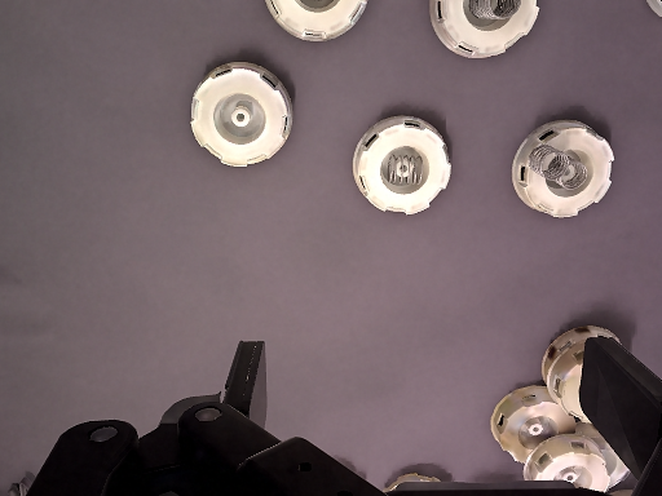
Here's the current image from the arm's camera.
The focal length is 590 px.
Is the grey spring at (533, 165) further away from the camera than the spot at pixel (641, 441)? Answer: yes
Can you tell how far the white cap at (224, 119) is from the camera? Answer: approx. 380 millimeters
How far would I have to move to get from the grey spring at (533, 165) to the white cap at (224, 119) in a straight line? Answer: approx. 203 millimeters
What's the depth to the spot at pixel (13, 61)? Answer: approx. 366 millimeters
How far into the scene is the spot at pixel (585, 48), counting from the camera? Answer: approx. 380 millimeters
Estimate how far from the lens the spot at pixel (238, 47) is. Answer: approx. 370 millimeters
